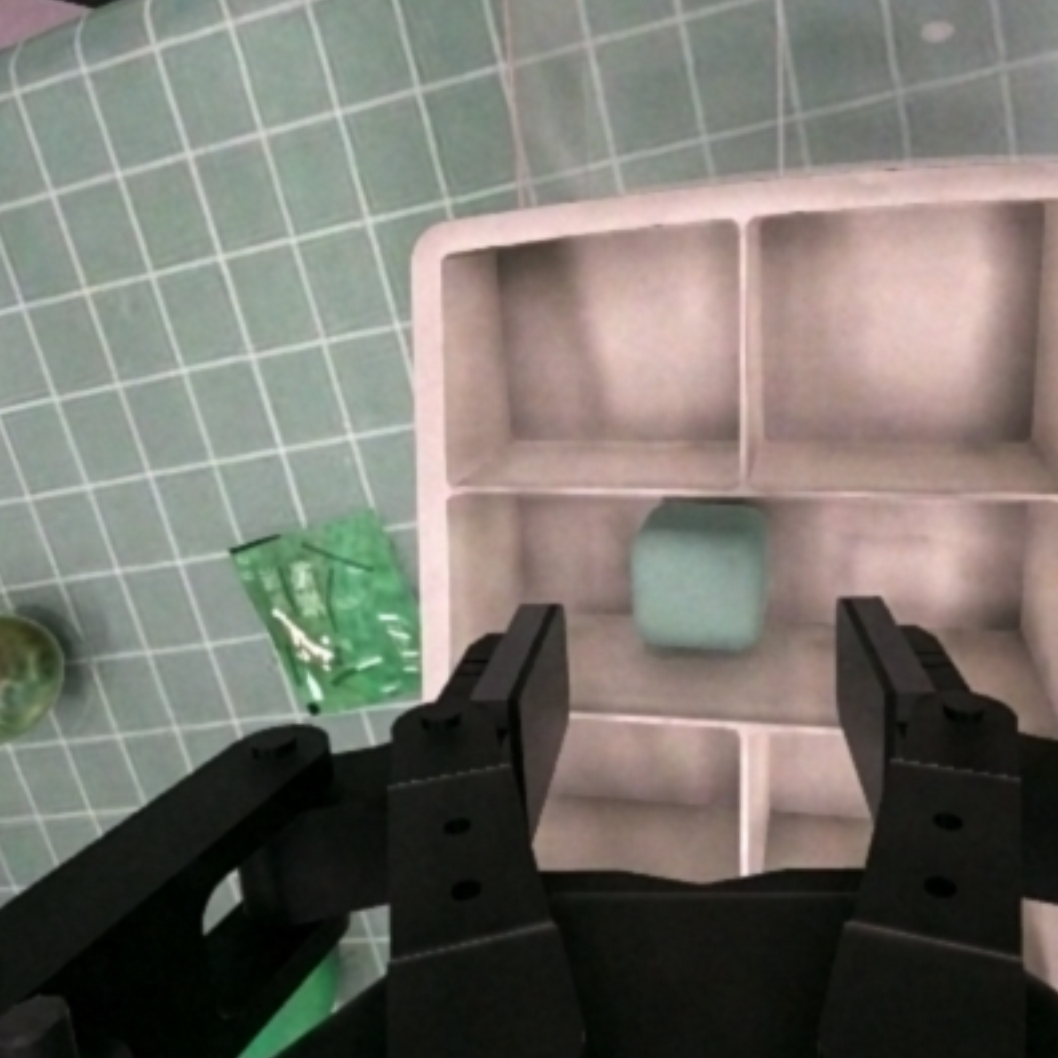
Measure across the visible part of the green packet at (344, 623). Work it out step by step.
Physical span ≈ 10.0 cm
Edges: (300, 529), (381, 702)
Span in the image = √((381 − 300)² + (702 − 529)²) = 191 px
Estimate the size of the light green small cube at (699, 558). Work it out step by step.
Physical span ≈ 3.1 cm
Edges: (699, 504), (699, 648)
Span in the image = 648 − 504 = 144 px
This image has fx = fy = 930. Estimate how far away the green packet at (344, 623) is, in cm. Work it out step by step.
Distance = focal length × physical span ÷ span in the image = 930 × 10.0 ÷ 191 = 48.7 cm
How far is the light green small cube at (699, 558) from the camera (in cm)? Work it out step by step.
Distance = focal length × physical span ÷ span in the image = 930 × 3.1 ÷ 144 = 20.0 cm
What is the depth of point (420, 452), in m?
0.184
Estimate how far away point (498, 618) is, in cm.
21.2
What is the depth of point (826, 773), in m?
0.227
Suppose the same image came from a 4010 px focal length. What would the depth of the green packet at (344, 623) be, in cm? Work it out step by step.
Distance = focal length × physical span ÷ span in the image = 4010 × 10.0 ÷ 191 = 209.9 cm
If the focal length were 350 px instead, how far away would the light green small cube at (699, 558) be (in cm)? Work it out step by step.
Distance = focal length × physical span ÷ span in the image = 350 × 3.1 ÷ 144 = 7.5 cm
